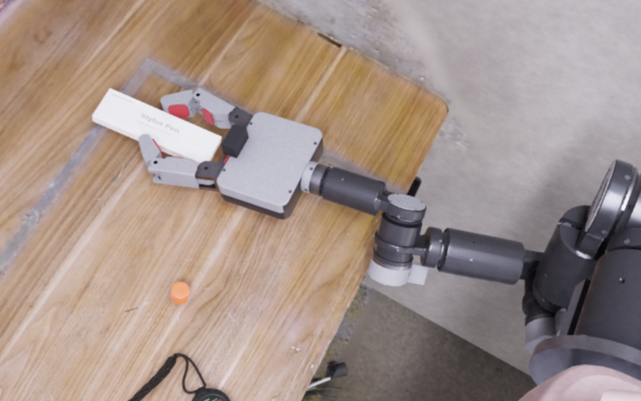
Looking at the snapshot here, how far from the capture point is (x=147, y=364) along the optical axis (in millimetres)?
1181

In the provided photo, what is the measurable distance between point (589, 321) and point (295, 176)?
1.616 ft

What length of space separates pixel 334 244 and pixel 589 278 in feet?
1.413

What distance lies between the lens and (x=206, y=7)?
4.838 feet

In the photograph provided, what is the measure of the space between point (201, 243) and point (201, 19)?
0.425 m

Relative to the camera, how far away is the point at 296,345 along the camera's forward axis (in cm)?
123.4

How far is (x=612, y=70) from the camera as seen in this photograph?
4.118 feet

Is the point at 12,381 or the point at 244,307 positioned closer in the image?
the point at 12,381

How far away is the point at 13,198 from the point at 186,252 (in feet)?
0.875

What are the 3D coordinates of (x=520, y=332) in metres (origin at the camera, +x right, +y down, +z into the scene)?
(0.498, 0.327, 2.045)

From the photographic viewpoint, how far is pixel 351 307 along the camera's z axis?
2.209 metres

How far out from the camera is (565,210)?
1.578 meters

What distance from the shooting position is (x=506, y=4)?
1253 millimetres

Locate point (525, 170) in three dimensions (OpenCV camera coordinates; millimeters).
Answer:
(383, -56, 1541)

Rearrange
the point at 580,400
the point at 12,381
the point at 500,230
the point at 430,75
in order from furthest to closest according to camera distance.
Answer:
the point at 500,230 > the point at 430,75 > the point at 12,381 > the point at 580,400

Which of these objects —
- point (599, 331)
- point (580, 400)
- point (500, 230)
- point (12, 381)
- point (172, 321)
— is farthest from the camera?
point (500, 230)

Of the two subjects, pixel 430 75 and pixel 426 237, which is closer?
pixel 426 237

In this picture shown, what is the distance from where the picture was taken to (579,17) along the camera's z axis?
1207 mm

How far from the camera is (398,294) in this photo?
2.194 metres

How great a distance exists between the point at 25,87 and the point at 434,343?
50.94 inches

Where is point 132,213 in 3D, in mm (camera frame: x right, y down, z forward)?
(-288, 21, 1277)

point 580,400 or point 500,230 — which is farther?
point 500,230

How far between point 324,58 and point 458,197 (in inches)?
17.38
